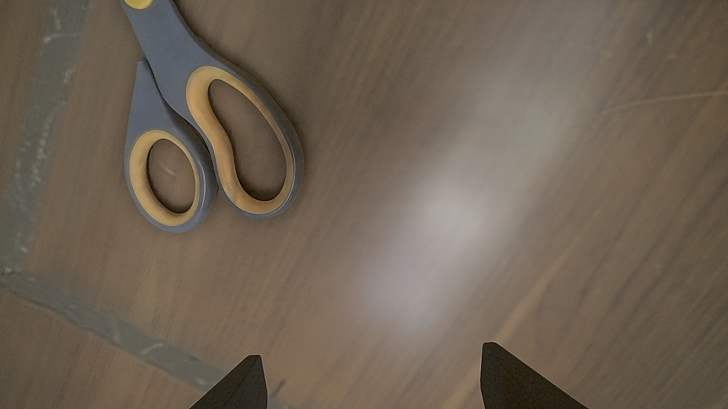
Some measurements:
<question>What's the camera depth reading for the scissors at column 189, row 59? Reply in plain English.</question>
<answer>Roughly 18.8 cm from the viewpoint.</answer>
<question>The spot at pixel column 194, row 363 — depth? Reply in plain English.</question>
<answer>Maybe 24.4 cm.</answer>
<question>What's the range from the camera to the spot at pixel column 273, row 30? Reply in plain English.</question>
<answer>Looks like 19.2 cm.</answer>
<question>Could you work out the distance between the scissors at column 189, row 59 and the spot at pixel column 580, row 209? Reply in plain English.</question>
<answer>Close to 18.1 cm.</answer>
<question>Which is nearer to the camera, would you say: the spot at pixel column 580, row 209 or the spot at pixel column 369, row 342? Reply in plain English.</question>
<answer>That would be the spot at pixel column 580, row 209.</answer>
